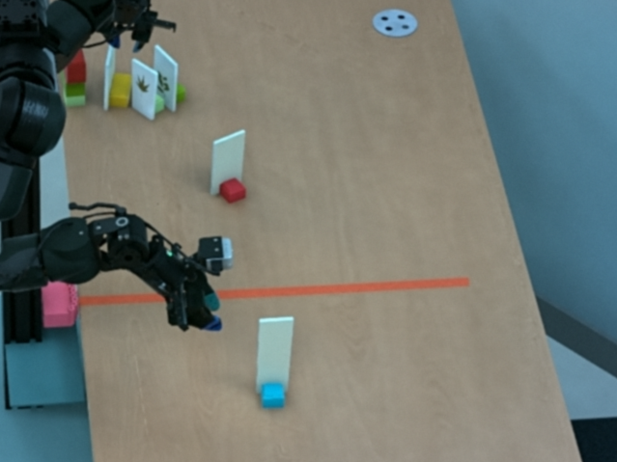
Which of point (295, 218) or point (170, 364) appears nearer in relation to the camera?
point (170, 364)

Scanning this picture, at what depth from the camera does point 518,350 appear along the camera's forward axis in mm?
4271

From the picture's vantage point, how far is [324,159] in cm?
460.4

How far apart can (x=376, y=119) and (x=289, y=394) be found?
0.694 m

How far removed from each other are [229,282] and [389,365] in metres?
0.304

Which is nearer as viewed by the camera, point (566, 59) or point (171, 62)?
point (171, 62)

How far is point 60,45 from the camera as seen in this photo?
4312 millimetres

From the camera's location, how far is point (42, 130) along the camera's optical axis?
3836mm

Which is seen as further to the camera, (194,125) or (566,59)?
(566,59)

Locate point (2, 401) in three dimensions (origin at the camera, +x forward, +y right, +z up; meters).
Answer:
(4.414, -0.484, -0.270)

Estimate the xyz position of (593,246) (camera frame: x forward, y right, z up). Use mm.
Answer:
(5210, 532, -29)

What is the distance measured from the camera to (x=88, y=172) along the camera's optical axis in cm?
454.9

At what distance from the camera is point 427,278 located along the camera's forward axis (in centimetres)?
438.9

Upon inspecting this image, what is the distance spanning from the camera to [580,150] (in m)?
5.112

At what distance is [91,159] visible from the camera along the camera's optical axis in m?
4.574

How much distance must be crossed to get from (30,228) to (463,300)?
2.269 feet

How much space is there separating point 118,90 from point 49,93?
0.823 meters
